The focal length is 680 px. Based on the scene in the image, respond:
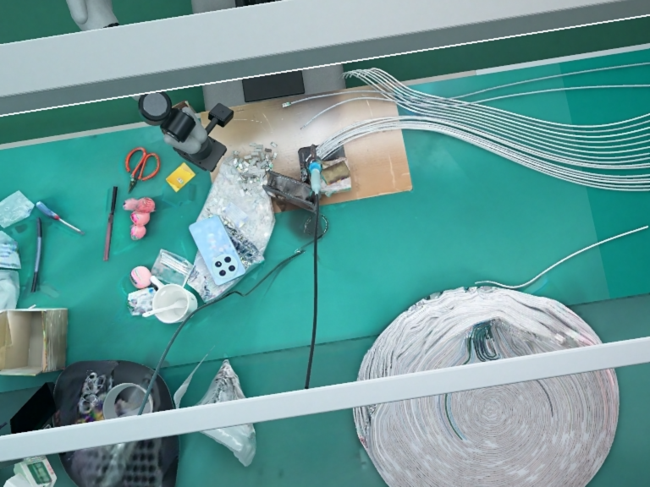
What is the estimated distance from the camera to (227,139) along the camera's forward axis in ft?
5.284

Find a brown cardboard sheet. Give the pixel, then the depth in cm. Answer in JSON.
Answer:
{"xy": [274, 119], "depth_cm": 161.5}

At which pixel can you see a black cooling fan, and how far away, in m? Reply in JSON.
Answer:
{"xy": [300, 193], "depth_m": 1.467}

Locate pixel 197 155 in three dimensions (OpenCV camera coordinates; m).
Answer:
(-0.270, -0.188, 1.434)

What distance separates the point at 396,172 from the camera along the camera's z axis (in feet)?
5.208

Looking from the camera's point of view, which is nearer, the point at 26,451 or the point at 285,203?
the point at 26,451

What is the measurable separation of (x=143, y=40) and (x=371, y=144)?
116.0cm

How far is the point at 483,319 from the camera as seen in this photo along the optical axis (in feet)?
4.789

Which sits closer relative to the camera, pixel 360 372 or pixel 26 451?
pixel 26 451

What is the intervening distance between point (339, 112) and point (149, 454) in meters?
0.892

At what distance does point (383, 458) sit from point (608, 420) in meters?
0.496

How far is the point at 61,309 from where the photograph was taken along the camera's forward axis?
152.6cm

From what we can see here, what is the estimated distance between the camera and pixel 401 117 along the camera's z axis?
1.601 meters

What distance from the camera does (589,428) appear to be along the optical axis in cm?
144.2

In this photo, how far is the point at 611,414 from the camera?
148.5cm

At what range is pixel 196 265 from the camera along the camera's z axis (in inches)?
61.05

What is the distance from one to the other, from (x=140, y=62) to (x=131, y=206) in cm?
114.7

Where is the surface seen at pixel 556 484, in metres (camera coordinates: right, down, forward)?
(0.491, 0.511, 1.434)

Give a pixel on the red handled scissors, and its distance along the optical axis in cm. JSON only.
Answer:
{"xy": [143, 161], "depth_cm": 160.0}

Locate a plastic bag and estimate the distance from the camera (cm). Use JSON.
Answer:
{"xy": [248, 255], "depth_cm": 154.1}

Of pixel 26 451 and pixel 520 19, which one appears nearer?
pixel 520 19
